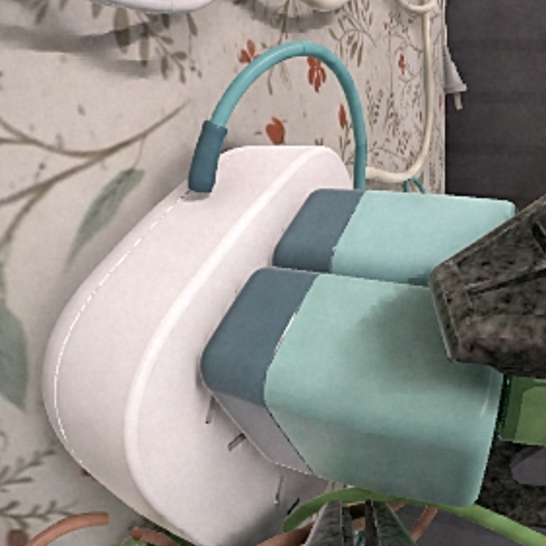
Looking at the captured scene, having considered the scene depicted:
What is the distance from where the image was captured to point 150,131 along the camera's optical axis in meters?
0.097

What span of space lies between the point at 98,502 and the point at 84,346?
5.0 cm

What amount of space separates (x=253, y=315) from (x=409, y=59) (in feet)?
0.874

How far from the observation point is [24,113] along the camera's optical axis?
0.227 ft

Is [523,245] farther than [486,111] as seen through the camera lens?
No

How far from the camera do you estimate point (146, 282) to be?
7.5 cm

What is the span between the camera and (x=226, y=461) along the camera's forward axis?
83 mm

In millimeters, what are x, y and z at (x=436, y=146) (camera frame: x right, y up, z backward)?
(145, 112, -368)

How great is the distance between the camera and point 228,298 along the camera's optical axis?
0.079 meters

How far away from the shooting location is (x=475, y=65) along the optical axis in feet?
1.317

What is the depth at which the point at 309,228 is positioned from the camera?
0.285 feet

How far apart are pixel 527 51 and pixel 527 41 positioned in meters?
0.011

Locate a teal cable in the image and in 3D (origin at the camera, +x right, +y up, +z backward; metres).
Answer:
(212,127), at (-0.012, 0.028, -0.084)

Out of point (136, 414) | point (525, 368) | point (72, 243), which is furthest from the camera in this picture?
point (72, 243)

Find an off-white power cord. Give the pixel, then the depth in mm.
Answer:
[428, 49], 290 mm

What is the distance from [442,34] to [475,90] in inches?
3.24

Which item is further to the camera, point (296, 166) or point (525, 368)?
point (296, 166)

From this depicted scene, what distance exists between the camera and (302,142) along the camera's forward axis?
0.159 m

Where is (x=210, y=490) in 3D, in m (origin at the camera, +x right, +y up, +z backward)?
(-0.013, -0.042, -0.079)
